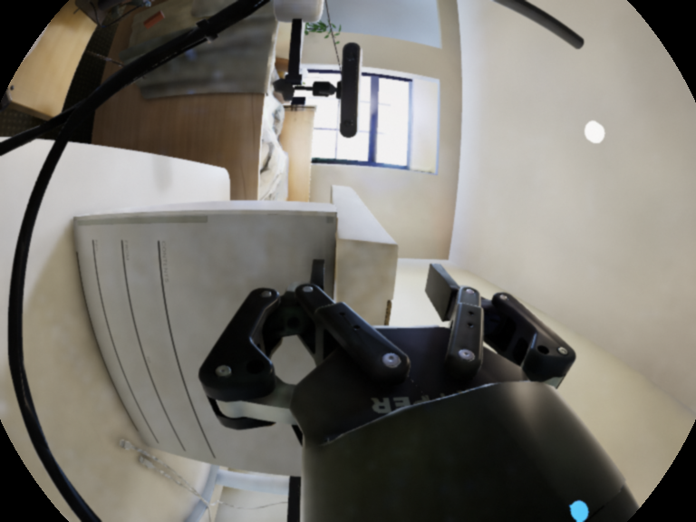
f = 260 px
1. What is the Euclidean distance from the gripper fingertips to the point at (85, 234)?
The gap between the jaw tips and the point at (85, 234) is about 26.7 centimeters.
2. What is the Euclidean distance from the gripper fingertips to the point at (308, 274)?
The gap between the jaw tips and the point at (308, 274) is about 4.9 centimeters.
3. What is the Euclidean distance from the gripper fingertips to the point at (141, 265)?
The gap between the jaw tips and the point at (141, 265) is about 19.0 centimeters.
